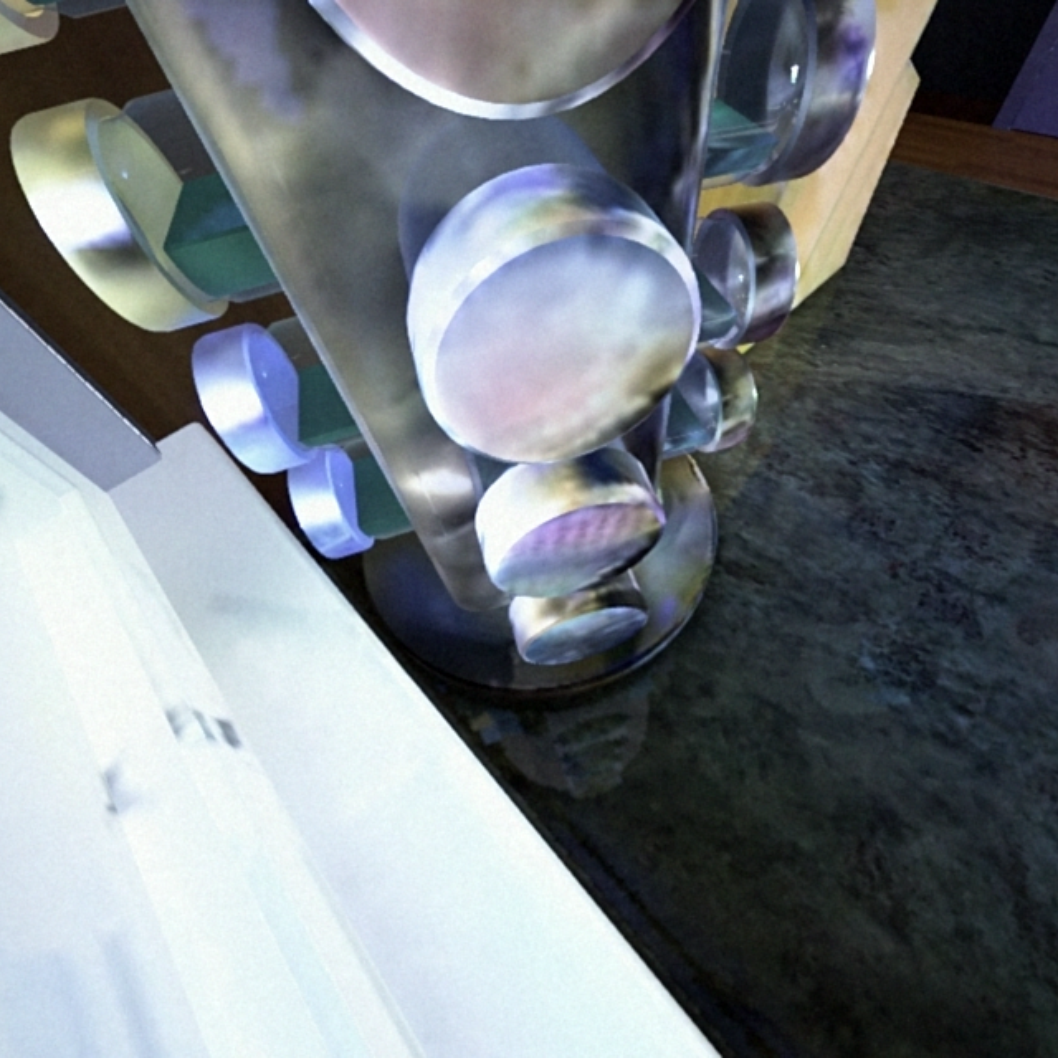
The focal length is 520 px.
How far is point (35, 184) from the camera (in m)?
0.103
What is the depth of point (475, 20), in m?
0.047
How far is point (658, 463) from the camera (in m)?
0.186
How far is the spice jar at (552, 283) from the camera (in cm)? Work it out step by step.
Real size ≈ 4.2 cm
Endpoints: (406, 299), (692, 269)
Size in the image = √((692 − 406)² + (299 − 269)²) = 288 px
Depth = focal length × real size / size in the image = 520 × 4.2 / 288 = 7.6 cm
